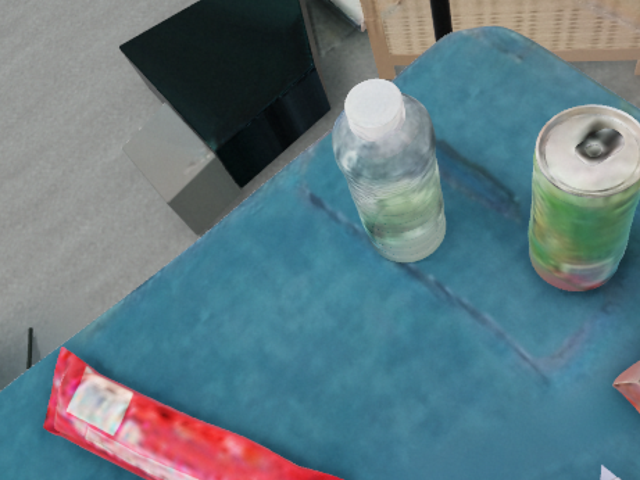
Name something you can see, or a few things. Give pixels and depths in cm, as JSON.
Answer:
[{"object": "green can", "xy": [586, 160], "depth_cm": 38.9}, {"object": "black cabinet", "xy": [246, 72], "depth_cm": 141.5}, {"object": "clear bottle", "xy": [378, 175], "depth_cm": 41.2}, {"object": "red long snack pack", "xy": [164, 441], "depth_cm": 48.0}]

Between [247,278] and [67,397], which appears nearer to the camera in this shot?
[67,397]

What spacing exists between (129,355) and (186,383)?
0.055 metres

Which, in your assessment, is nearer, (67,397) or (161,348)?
(67,397)

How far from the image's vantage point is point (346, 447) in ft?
1.646

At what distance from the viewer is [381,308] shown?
534 mm

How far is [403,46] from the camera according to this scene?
1420 millimetres

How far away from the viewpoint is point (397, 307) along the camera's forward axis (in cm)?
53.2

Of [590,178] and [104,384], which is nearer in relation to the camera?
[590,178]

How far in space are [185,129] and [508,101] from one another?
0.919m

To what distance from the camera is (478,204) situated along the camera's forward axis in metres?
0.549

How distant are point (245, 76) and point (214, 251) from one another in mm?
896

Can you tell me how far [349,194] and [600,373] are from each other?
0.214 meters

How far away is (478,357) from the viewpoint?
0.507 m

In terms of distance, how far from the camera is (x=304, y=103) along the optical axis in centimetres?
144.7

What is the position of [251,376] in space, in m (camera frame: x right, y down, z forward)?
(-0.051, 0.099, 0.534)

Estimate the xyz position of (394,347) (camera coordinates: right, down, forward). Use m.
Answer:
(0.051, 0.075, 0.521)

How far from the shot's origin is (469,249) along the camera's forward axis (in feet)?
1.762
